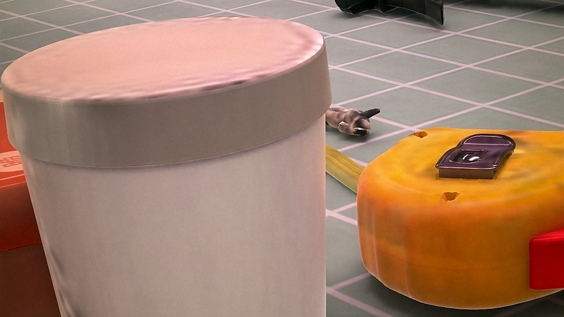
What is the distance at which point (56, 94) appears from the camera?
0.985 feet

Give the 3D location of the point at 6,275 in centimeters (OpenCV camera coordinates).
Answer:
(-7.3, 3.1, 36.4)

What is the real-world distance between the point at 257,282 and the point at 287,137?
0.112 ft

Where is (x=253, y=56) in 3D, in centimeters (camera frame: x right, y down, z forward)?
(-0.7, -2.3, 31.5)

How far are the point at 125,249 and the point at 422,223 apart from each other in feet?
0.281

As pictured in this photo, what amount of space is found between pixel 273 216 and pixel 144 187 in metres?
0.031

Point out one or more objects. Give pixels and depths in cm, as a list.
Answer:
- yellow tape measure (437, 229): 35.1 cm

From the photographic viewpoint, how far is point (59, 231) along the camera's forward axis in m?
0.315

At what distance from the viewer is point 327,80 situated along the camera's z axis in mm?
322

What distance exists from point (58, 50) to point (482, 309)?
12.8cm

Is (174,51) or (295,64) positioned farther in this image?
(174,51)

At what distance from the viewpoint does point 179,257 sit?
30.5cm

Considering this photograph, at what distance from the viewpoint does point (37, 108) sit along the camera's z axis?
0.988 feet

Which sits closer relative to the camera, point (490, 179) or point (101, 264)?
point (101, 264)

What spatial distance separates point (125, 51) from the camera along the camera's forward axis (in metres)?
0.333

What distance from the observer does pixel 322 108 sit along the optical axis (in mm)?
316

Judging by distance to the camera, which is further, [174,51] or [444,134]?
[444,134]

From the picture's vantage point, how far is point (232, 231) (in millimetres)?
306
